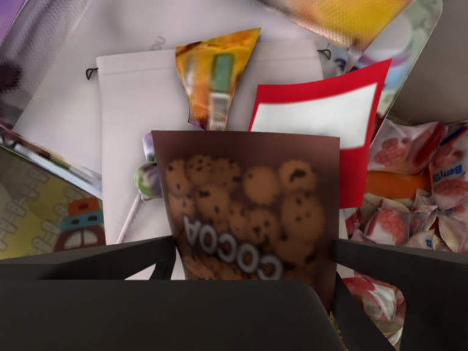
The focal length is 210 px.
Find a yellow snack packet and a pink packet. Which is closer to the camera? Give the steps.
Yellow snack packet: at (206, 64), depth ≈ 15.2 cm
Pink packet: at (398, 230), depth ≈ 32.2 cm
Comparison: 15.2 < 32.2
Answer: yellow snack packet
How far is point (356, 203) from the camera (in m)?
0.139
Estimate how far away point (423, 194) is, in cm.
35.9
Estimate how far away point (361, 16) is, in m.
0.145
